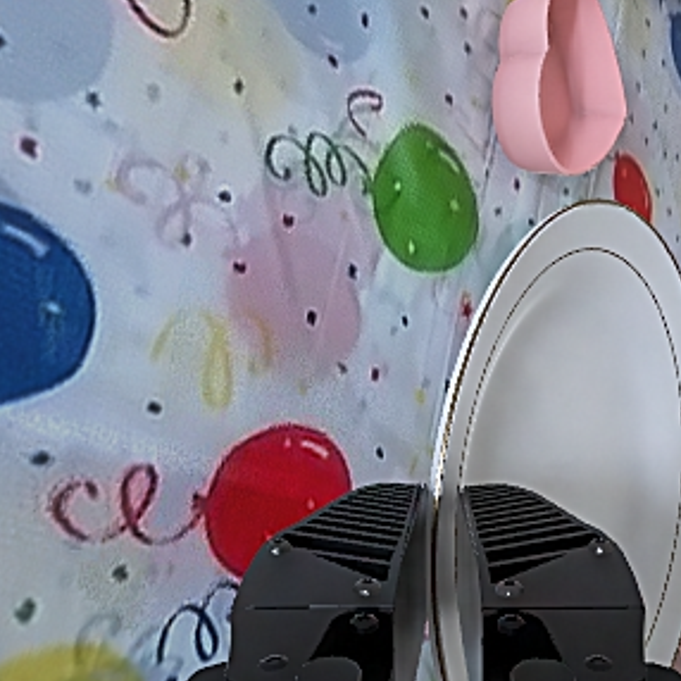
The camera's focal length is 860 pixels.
Euclidean the spot at pixel (x=625, y=670)–the pink heart dish @ (x=551, y=22) = 26 cm
estimated depth of the pink heart dish @ (x=551, y=22) = 31 cm
farther from viewpoint the spot at pixel (x=525, y=151) vs the spot at pixel (x=625, y=670) = the spot at pixel (x=525, y=151)
the spot at pixel (x=608, y=294) z-depth = 24 cm
